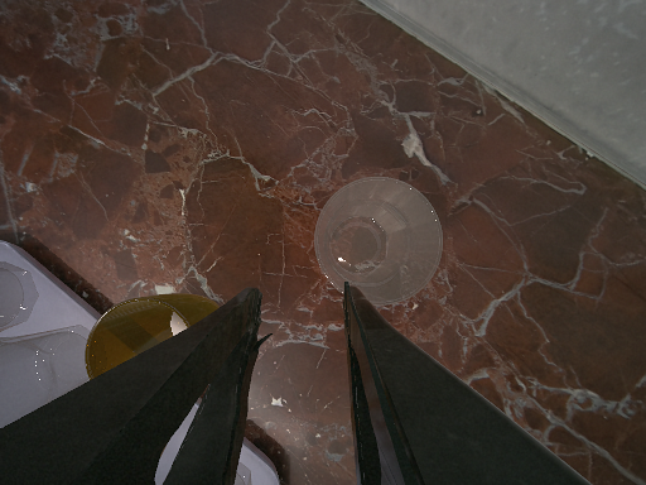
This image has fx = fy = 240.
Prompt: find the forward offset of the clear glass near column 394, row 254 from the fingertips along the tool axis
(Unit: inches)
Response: 4.5 in.

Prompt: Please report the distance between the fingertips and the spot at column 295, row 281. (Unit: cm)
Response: 15.1 cm.

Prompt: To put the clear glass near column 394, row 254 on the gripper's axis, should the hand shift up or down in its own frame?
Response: Down.

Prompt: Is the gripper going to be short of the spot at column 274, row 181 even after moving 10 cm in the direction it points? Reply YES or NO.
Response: YES.

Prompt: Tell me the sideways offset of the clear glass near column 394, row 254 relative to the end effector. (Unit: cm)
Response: 7.2 cm to the right.

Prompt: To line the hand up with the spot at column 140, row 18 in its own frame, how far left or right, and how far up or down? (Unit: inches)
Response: 7.3 in to the left, 5.9 in up.

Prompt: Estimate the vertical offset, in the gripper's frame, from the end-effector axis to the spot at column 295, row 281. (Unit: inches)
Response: 3.4 in down.

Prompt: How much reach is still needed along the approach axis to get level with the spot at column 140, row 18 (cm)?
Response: 26.6 cm.

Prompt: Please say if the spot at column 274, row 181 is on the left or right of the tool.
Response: Left.

